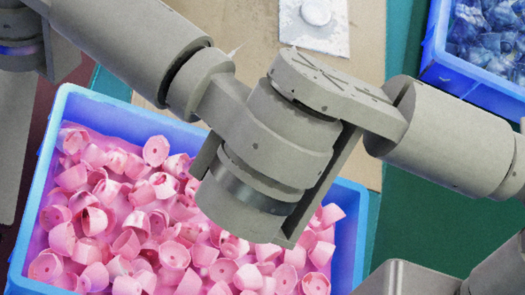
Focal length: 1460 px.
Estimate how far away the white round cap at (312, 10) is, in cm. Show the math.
True size: about 4.8 cm
Edges: (302, 1), (327, 25)
Apparent size = sqrt((327 - 302)^2 + (25 - 1)^2) = 35 px
Distance = focal length * true size / apparent size = 1460 * 4.8 / 35 = 200.2 cm
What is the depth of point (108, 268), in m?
1.581
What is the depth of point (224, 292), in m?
1.617
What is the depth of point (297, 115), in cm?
113.5
